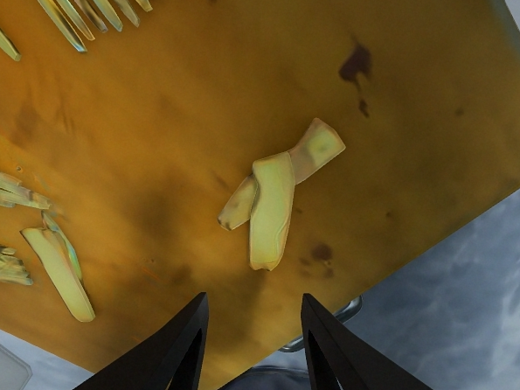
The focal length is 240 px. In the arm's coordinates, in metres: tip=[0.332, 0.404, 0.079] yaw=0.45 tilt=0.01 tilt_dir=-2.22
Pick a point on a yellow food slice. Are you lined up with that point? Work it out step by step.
Yellow food slice: at (276, 196)
Where the gripper would land: (255, 250)
Offset right in the picture ≈ 0.011 m
Offset up in the picture ≈ 0.036 m
Picture right, in the arm's axes = (cos(yaw), sin(yaw)) = (cos(0.45), sin(0.45)) = (0.900, 0.435)
Picture up, in the arm's axes = (-sin(yaw), cos(yaw)) = (-0.435, 0.900)
Move = offset right · picture right + offset up · picture up = 0.011 · (0.900, 0.435) + 0.036 · (-0.435, 0.900) = (-0.006, 0.037) m
Goal = tip + move = (0.332, 0.404) + (-0.006, 0.037) = (0.326, 0.441) m
Length of the move = √((-0.006)² + 0.037²) = 0.037 m
Lined up (within 0.02 m)? 0.037 ≥ 0.02, so no
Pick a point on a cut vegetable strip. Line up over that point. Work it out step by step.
Cut vegetable strip: at (109, 14)
Where the gripper would land: (255, 250)
Offset right in the picture ≈ -0.062 m
Offset up in the picture ≈ 0.113 m
Picture right, in the arm's axes = (cos(yaw), sin(yaw)) = (cos(0.45), sin(0.45)) = (0.900, 0.435)
Picture up, in the arm's axes = (-sin(yaw), cos(yaw)) = (-0.435, 0.900)
Move = offset right · picture right + offset up · picture up = -0.062 · (0.900, 0.435) + 0.113 · (-0.435, 0.900) = (-0.105, 0.075) m
Goal = tip + move = (0.332, 0.404) + (-0.105, 0.075) = (0.227, 0.479) m
Length of the move = √((-0.105)² + 0.075²) = 0.129 m
Lined up before moving (within 0.02 m)? 0.129 ≥ 0.02, so no
